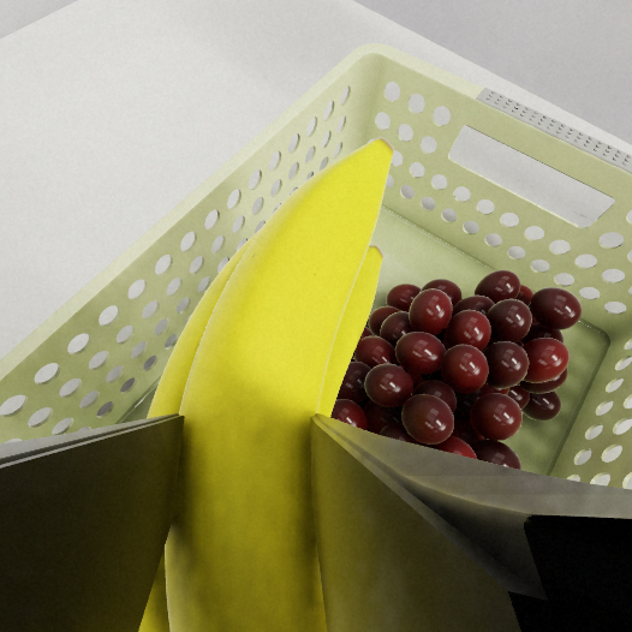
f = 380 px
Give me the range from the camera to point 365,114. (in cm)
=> It's roughly 23 cm from the lens.
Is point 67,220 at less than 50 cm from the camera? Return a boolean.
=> True
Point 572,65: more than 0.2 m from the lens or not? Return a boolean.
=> True
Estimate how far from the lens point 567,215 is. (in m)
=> 0.29 m from the camera.
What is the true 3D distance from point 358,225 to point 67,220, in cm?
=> Straight line: 23 cm.
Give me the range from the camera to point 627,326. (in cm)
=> That's 23 cm.
